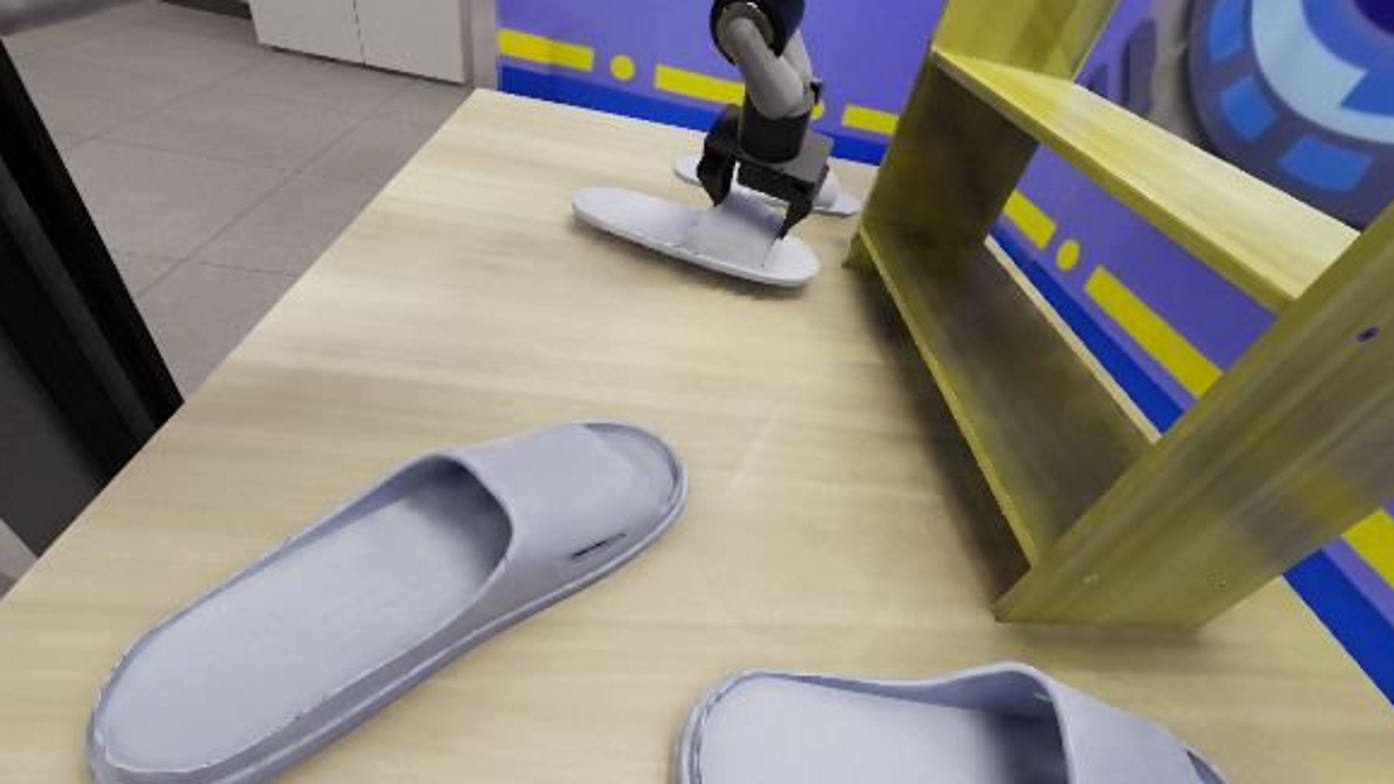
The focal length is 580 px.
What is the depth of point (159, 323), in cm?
136.7
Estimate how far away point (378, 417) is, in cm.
37.5
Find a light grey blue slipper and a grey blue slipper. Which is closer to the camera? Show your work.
Light grey blue slipper: pixel (755, 251), depth ≈ 55.0 cm
Grey blue slipper: pixel (849, 782), depth ≈ 25.8 cm
Depths: 25.8 < 55.0
Closer: grey blue slipper
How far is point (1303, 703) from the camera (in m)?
0.358
